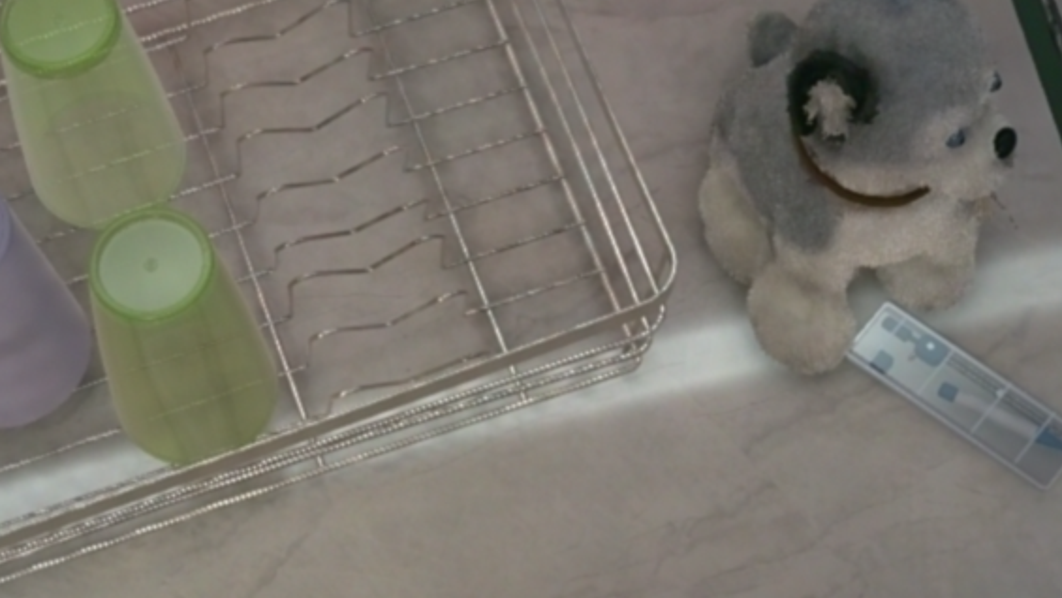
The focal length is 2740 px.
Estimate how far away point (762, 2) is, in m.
1.504
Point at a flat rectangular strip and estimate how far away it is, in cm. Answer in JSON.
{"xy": [950, 392], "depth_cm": 138.7}
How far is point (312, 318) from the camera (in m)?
1.434
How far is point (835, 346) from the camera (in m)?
1.383
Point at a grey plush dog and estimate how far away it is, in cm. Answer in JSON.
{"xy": [826, 117], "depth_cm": 123.9}
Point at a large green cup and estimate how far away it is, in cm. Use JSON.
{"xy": [94, 59], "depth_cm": 130.8}
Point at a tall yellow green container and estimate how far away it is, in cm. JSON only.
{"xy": [171, 409], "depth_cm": 131.4}
